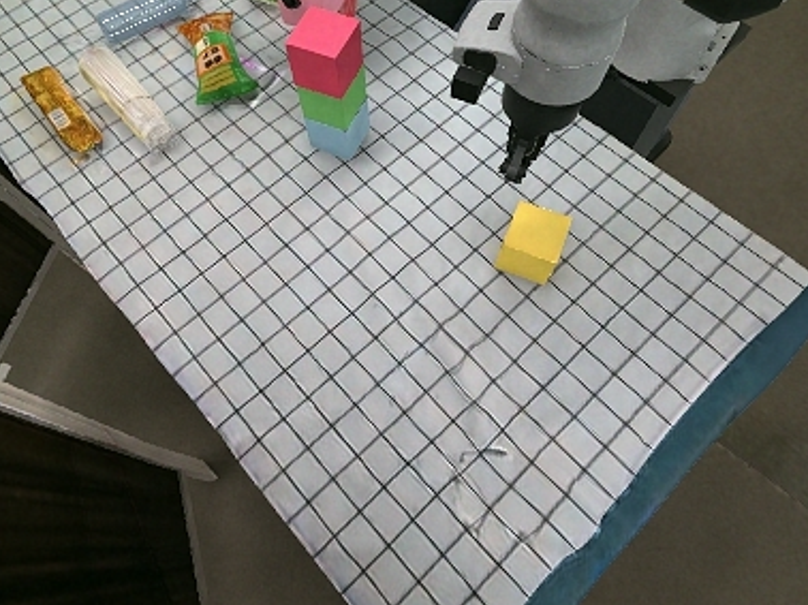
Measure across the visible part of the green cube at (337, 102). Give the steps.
True size ≈ 9.2 cm
Opposite edges: (303, 113), (365, 93)
Size in the image = √((365 − 303)² + (113 − 93)²) = 65 px
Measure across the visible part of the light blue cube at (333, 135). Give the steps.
True size ≈ 9.8 cm
Opposite edges: (310, 144), (369, 124)
Size in the image = √((369 − 310)² + (144 − 124)²) = 62 px
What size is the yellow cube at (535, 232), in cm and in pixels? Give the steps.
True size ≈ 9.8 cm
Opposite edges: (521, 277), (544, 207)
Size in the image = √((544 − 521)² + (277 − 207)²) = 74 px
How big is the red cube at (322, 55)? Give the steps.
True size ≈ 10.0 cm
Opposite edges: (312, 91), (336, 12)
Size in the image = √((336 − 312)² + (91 − 12)²) = 83 px
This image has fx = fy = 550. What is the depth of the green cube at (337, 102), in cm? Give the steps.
Distance = focal length × true size / size in the image = 550 × 9.2 / 65 = 77.8 cm
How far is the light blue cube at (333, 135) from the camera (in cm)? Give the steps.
Distance = focal length × true size / size in the image = 550 × 9.8 / 62 = 86.9 cm
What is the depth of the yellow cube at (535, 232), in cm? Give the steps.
Distance = focal length × true size / size in the image = 550 × 9.8 / 74 = 72.8 cm
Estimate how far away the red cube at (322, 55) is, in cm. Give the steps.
Distance = focal length × true size / size in the image = 550 × 10.0 / 83 = 66.3 cm
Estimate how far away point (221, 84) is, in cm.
88.8
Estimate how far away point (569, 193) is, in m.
0.80
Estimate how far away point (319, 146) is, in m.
0.85
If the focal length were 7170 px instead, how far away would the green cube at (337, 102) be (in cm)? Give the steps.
Distance = focal length × true size / size in the image = 7170 × 9.2 / 65 = 1014.8 cm
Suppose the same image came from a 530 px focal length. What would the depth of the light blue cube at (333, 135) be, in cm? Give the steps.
Distance = focal length × true size / size in the image = 530 × 9.8 / 62 = 83.8 cm
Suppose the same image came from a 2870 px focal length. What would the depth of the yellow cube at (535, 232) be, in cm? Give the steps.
Distance = focal length × true size / size in the image = 2870 × 9.8 / 74 = 380.1 cm
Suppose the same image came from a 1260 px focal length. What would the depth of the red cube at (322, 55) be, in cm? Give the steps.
Distance = focal length × true size / size in the image = 1260 × 10.0 / 83 = 151.8 cm
